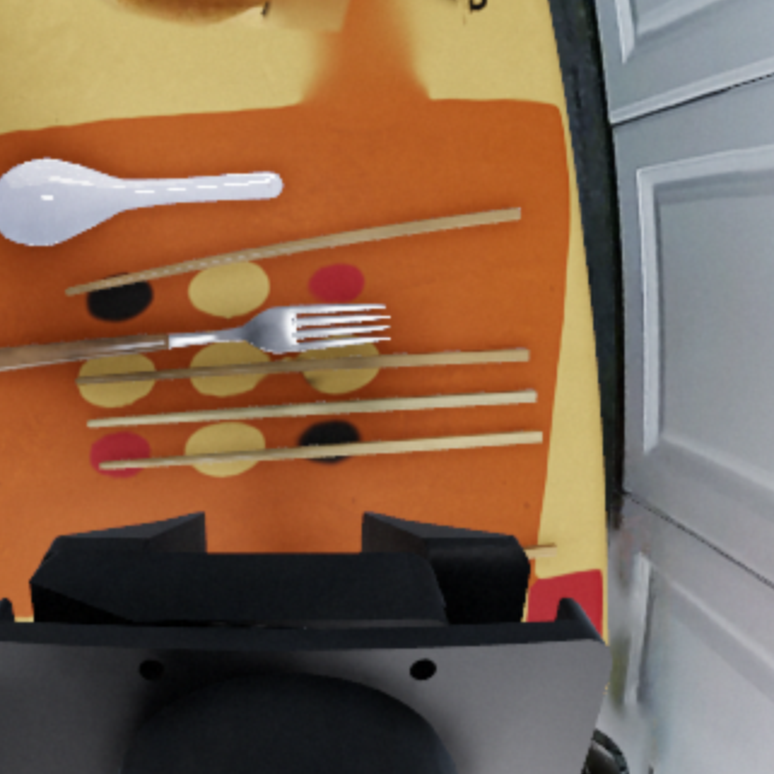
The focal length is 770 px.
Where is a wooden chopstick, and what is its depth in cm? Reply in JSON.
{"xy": [372, 449], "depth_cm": 38.8}
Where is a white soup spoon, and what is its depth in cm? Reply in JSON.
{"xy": [63, 186], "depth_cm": 35.0}
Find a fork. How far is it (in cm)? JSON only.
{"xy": [285, 338], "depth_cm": 37.7}
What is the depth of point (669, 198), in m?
0.689
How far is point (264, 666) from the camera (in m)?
0.109
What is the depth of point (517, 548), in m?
0.135
